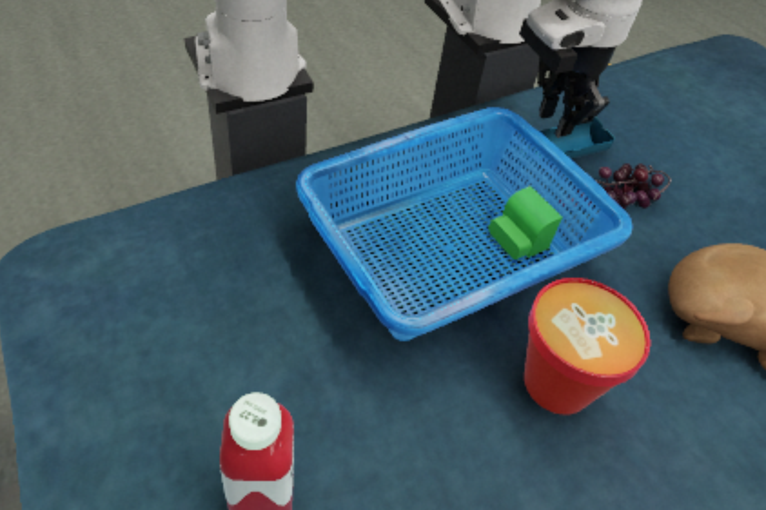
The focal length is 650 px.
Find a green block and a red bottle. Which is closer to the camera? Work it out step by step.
Green block: at (534, 220), depth ~ 83.5 cm
Red bottle: at (269, 483), depth ~ 53.2 cm
Comparison: 53.2 < 83.5
Closer: red bottle
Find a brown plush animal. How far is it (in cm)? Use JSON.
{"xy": [701, 284], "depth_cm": 76.8}
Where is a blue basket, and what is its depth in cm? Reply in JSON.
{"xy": [405, 325], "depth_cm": 66.9}
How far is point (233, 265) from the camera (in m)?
0.840
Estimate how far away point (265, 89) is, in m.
1.059
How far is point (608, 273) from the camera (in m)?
0.858
